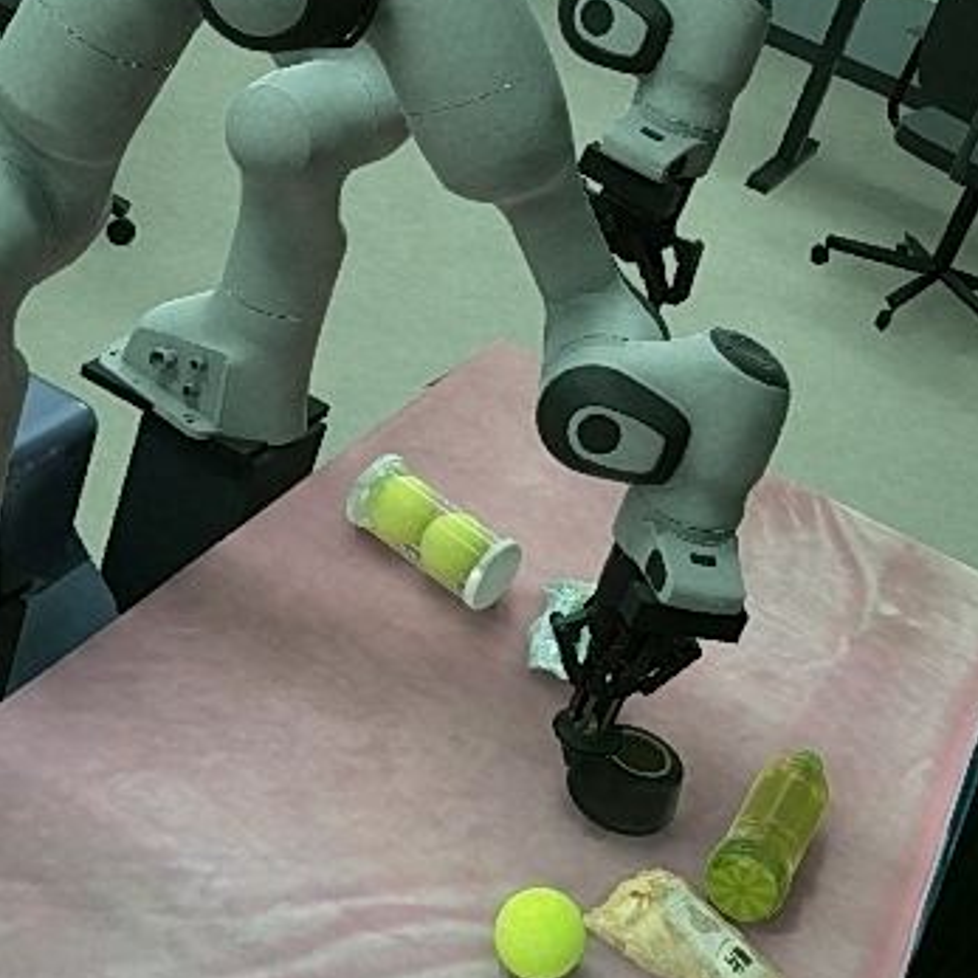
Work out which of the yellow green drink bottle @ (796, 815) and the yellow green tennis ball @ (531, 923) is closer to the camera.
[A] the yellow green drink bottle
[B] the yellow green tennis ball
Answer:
B
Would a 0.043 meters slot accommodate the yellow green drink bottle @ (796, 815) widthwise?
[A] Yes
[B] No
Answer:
B
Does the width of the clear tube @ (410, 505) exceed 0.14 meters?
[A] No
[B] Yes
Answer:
A
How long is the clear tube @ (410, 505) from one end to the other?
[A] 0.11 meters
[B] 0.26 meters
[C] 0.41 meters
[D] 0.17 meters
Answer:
D
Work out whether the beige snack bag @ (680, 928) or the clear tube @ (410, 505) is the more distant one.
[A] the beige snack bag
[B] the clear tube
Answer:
B
